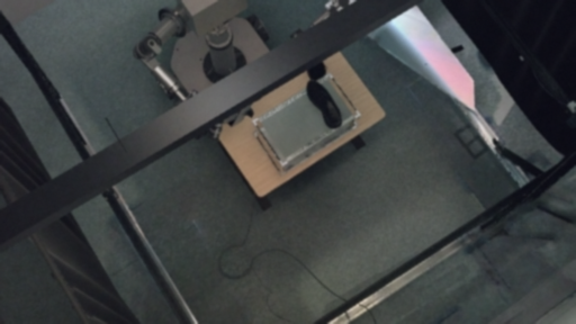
What depth does the camera see the black sneaker at x=332, y=117 at? Say it as you would aloud.
Answer: Fourteen feet
The spot at pixel x=188, y=41 vs the spot at pixel x=107, y=299: is the first one nearer the camera? True or false?
Answer: False
Give the depth of the spot at pixel x=170, y=299 relative to the camera. Say it as you would aloud.
Answer: Twelve feet
